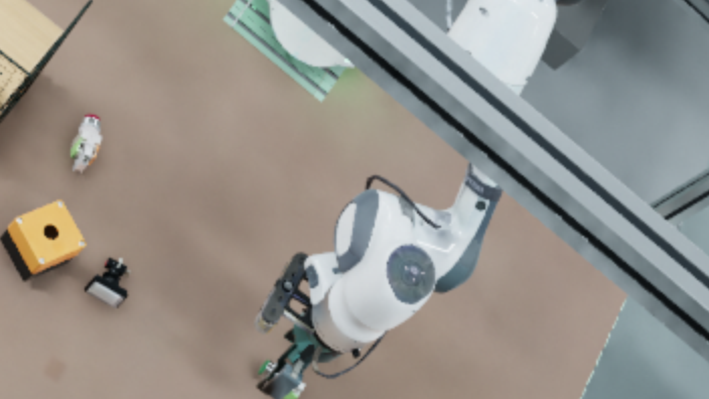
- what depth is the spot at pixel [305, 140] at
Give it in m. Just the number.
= 2.55
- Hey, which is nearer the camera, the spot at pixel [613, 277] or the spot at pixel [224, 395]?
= spot at pixel [613, 277]
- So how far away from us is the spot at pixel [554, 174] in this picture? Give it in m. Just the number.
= 1.12
